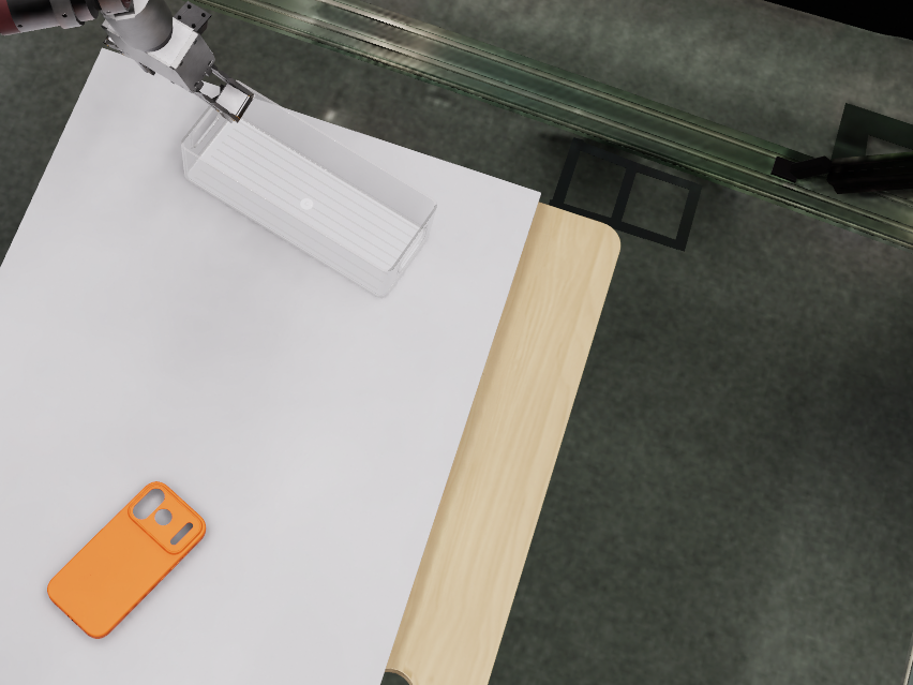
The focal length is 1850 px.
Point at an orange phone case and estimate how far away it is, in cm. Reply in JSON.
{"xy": [109, 565], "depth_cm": 175.9}
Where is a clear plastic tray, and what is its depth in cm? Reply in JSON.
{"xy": [281, 168], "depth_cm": 195.4}
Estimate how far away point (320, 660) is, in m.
1.75
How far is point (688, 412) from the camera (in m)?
2.59
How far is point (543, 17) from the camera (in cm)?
283.8
